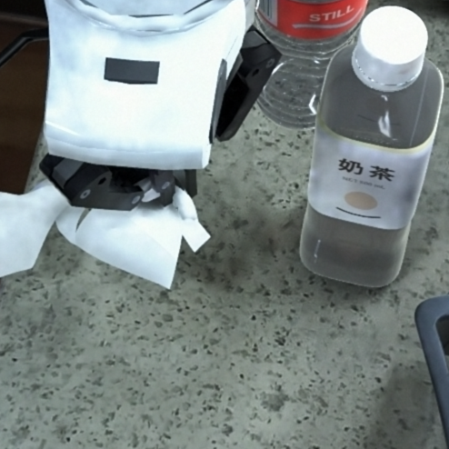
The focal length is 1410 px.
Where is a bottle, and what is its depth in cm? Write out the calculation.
Position in the image: (352, 154)
Edges: (312, 154), (424, 178)
Apparent span = sqrt((424 - 312)^2 + (178 - 154)^2) = 115 px
Actual span ≈ 5.6 cm
Distance = focal length * actual span / apparent span = 1410 * 5.6 / 115 = 68.7 cm
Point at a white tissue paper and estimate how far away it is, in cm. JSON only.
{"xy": [24, 223], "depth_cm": 76.4}
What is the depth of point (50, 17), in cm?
54.7
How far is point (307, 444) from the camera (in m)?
0.76
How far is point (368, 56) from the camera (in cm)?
63.2
